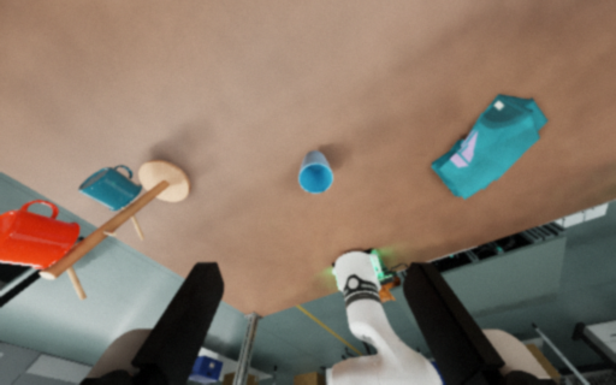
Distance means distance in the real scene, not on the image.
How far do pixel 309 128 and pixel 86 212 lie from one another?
77.8 centimetres

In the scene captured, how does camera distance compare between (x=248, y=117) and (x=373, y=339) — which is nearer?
(x=248, y=117)

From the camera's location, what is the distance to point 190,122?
45.5 cm

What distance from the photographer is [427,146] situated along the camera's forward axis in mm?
489

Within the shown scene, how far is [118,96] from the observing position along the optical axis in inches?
16.74

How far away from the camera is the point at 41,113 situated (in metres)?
0.444

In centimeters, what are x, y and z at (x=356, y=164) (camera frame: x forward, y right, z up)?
(51.7, 13.6, 7.9)

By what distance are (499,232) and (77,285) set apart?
1.130m

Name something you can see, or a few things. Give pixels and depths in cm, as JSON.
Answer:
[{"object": "blue mug", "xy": [104, 187], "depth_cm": 37.5}, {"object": "blue cup", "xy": [315, 167], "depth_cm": 51.7}, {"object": "red mug", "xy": [33, 241], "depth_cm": 26.7}, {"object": "wooden mug tree", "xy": [157, 179], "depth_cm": 52.7}]

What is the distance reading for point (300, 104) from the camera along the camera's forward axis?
43.4cm

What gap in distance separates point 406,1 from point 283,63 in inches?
9.85

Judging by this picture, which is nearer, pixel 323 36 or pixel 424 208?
pixel 323 36

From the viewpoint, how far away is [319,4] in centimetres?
34.3

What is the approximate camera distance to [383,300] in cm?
151.6

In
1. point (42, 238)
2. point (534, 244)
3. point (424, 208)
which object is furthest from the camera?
point (534, 244)

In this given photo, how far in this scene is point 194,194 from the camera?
0.570 m

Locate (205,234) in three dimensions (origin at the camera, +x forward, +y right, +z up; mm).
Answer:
(662, -366, -148)

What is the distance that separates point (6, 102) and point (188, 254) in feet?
1.915
